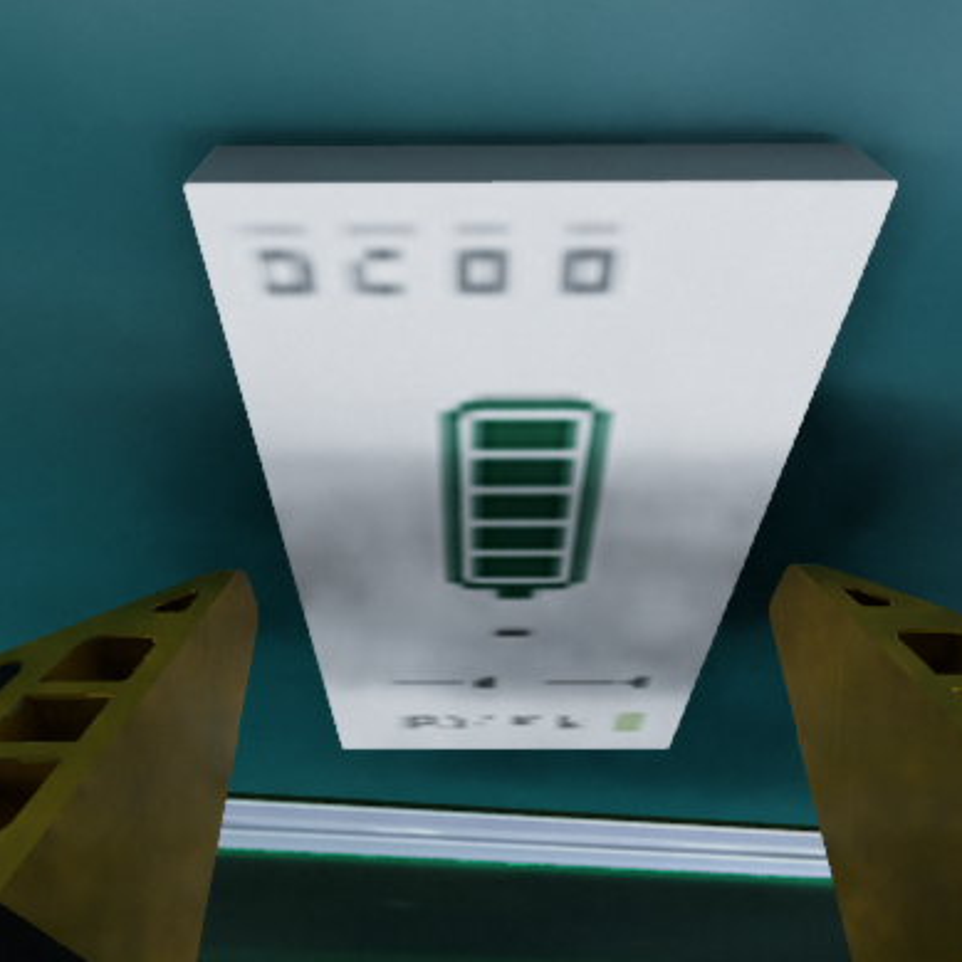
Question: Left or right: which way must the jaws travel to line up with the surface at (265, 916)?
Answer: left

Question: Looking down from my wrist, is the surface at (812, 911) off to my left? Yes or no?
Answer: no

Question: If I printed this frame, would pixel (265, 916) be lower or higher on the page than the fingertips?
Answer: lower

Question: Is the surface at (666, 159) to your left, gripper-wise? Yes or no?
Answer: no

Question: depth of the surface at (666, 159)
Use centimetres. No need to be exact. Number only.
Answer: 8

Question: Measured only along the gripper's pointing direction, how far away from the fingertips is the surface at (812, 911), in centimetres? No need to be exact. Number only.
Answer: 3

